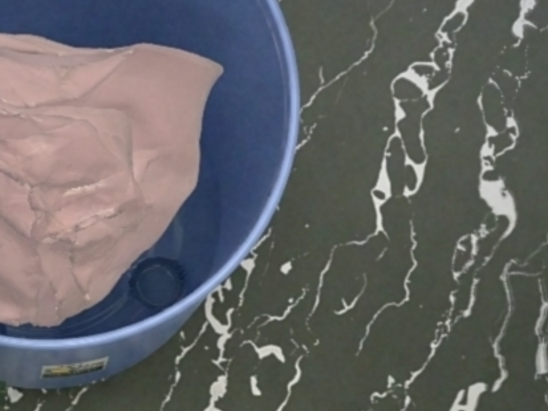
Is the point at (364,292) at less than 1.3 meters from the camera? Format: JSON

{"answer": false}

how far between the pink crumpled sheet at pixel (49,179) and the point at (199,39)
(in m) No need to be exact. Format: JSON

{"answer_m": 0.3}

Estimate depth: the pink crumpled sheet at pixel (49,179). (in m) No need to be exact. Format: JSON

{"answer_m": 2.0}

